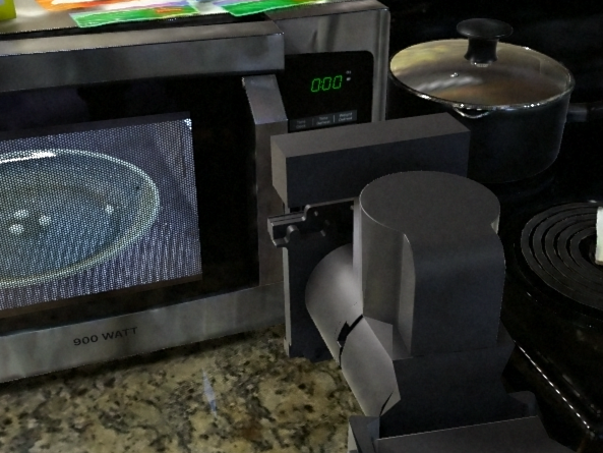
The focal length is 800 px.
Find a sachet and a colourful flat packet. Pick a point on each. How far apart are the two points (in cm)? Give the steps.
Sachet: at (242, 6), depth ≈ 61.5 cm
Colourful flat packet: at (132, 10), depth ≈ 59.3 cm
Difference in the image plane ≈ 7.8 cm
Depth difference = 61.5 − 59.3 = 2.2 cm
Straight-line distance = √(difference in the image plane² + depth difference²) = √(7.8² + 2.2²) = 8.1 cm
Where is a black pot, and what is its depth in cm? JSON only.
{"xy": [525, 131], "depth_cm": 81.2}
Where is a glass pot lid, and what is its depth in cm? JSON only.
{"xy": [438, 64], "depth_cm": 86.2}
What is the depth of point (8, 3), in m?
0.567
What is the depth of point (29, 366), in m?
0.629
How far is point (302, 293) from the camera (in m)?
0.425
